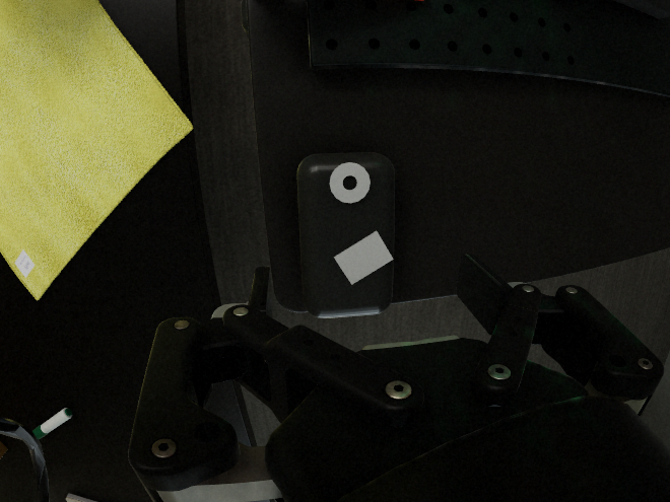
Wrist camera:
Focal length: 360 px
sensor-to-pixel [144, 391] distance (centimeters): 7.5
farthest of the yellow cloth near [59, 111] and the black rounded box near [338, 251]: yellow cloth
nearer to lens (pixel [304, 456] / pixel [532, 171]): pixel [304, 456]
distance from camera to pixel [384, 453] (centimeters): 6.6
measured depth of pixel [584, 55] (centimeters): 20.0
